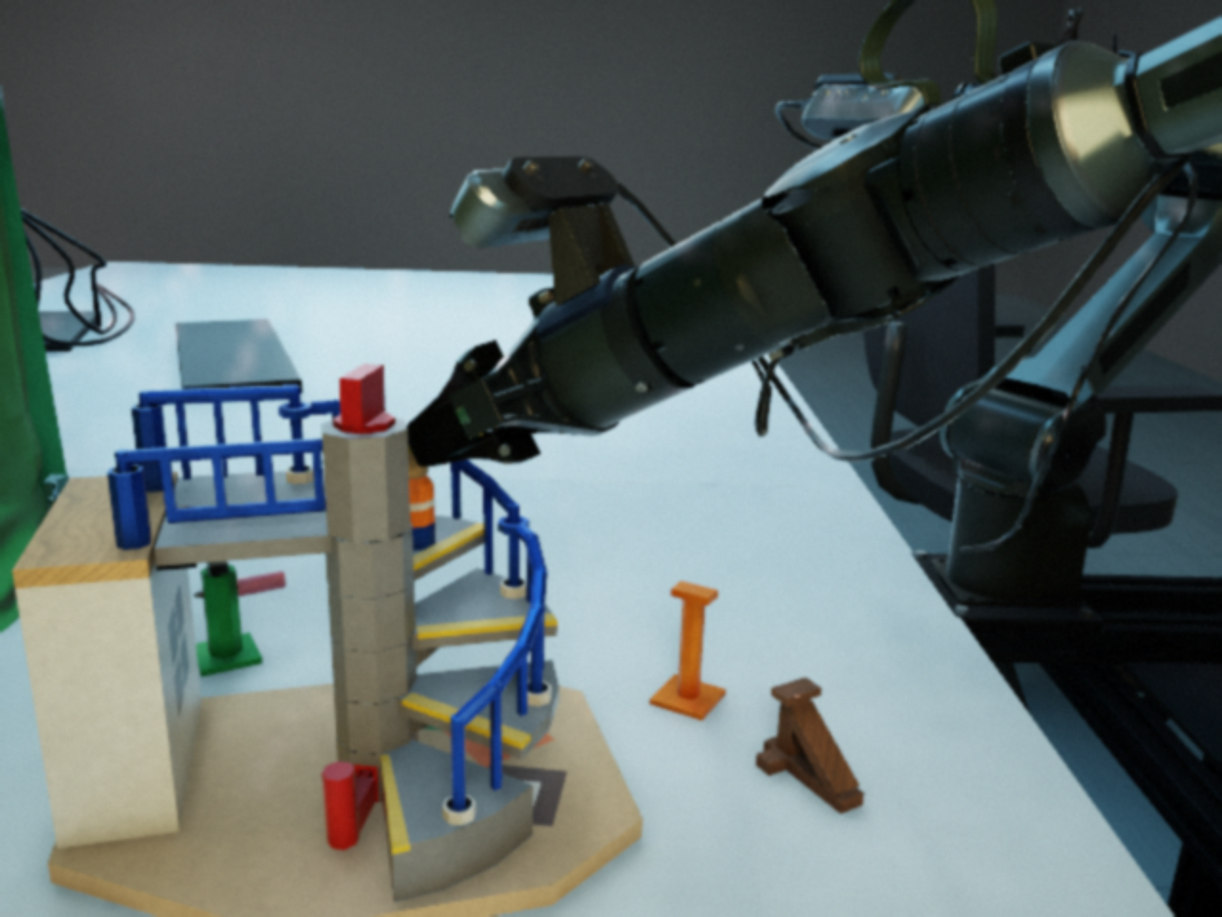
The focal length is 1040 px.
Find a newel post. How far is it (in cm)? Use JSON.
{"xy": [382, 484], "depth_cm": 47.4}
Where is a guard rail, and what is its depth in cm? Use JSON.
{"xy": [245, 449], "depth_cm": 46.8}
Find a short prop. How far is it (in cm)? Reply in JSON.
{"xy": [795, 749], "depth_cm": 58.0}
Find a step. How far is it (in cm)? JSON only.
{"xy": [463, 845], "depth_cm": 46.7}
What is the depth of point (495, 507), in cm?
95.6
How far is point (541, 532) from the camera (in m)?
0.902
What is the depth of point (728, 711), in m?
0.638
